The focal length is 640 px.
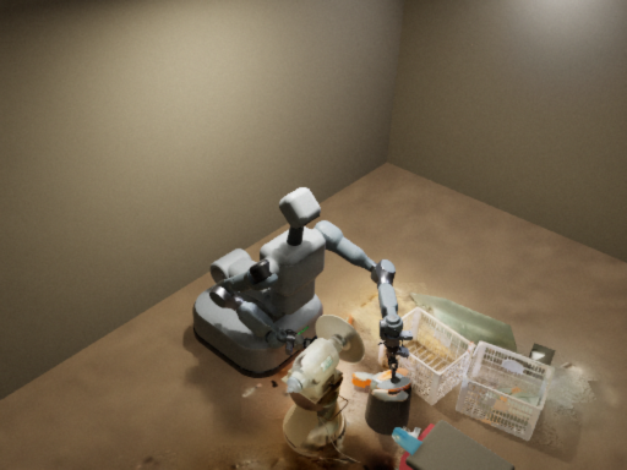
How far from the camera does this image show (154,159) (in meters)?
3.316

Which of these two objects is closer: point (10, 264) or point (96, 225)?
point (10, 264)

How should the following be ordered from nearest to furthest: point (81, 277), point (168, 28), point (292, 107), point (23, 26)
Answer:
point (23, 26), point (168, 28), point (81, 277), point (292, 107)

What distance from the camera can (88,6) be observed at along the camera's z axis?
2.691m

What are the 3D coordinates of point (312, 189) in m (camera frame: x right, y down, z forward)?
(-0.004, -0.329, 4.568)

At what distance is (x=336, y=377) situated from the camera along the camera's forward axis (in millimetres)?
2891

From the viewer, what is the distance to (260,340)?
3.211m

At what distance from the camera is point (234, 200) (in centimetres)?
394.5

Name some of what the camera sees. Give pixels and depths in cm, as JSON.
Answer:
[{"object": "grinding wheel", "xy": [350, 354], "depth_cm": 292.5}, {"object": "cream grinder motor", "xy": [317, 367], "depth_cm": 272.9}, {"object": "white plastic crate", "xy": [435, 387], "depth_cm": 314.3}]

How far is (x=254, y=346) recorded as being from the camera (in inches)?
125.72

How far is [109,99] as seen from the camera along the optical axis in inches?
116.39

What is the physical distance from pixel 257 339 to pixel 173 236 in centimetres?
85.9

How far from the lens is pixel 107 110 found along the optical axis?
9.746 feet

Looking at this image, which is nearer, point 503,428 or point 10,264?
point 10,264

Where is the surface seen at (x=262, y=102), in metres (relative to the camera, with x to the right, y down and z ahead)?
(-0.301, -0.787, 3.777)

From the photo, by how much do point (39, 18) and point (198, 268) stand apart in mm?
1806

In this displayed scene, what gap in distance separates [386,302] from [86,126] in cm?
158.8

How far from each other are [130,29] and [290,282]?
1.359 meters
